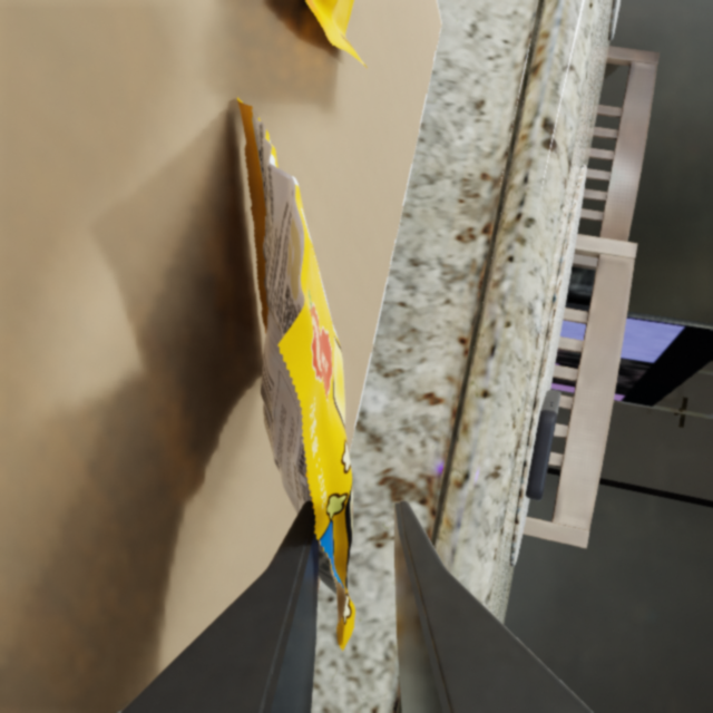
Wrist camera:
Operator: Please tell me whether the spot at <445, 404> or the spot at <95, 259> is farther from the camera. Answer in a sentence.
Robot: Comparing the spot at <445, 404> with the spot at <95, 259>, the object at greater depth is the spot at <445, 404>.
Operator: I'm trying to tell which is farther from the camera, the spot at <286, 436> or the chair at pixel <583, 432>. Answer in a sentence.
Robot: Comparing the chair at pixel <583, 432> and the spot at <286, 436>, the more distant object is the chair at pixel <583, 432>.
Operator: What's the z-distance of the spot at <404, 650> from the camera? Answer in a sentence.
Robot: The camera sees the spot at <404, 650> at a depth of 5.2 inches.
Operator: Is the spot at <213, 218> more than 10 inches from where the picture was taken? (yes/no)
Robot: no
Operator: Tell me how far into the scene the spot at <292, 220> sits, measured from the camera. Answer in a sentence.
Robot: Along the camera's viewing axis, the spot at <292, 220> is 5.4 inches out.
